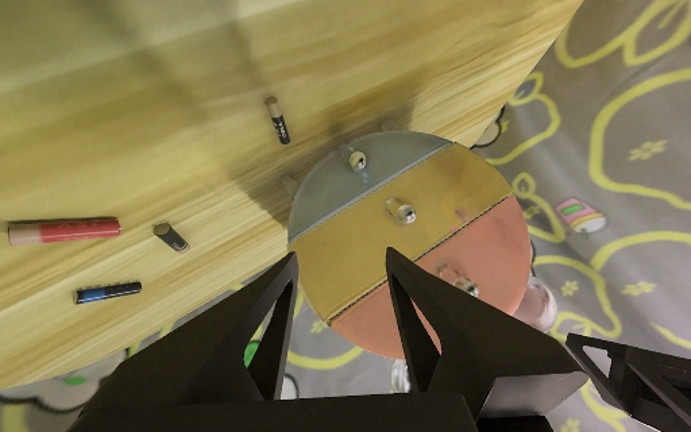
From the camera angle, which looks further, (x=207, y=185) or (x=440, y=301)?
(x=207, y=185)

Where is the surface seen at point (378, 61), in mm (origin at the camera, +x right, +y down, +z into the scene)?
(32, -147, 197)

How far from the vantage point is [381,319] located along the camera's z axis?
174mm

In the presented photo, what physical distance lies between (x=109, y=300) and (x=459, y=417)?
0.393 m

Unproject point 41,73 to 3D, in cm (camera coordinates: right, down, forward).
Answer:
(-14.6, -6.8, 9.9)

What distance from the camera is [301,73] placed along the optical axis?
0.545ft

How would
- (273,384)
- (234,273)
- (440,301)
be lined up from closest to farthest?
1. (440,301)
2. (273,384)
3. (234,273)

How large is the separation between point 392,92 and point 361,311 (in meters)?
0.238

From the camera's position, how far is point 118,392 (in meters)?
0.038

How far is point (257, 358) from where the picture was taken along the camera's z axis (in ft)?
0.282

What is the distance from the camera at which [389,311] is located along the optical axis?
17.5cm

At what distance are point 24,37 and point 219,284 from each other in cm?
38.6

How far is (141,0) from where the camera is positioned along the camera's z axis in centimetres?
9.8

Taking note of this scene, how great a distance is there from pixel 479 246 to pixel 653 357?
16.3 centimetres

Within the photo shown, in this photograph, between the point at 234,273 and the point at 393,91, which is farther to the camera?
the point at 234,273

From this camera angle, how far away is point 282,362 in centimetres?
8.8

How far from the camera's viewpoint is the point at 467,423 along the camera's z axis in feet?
0.110
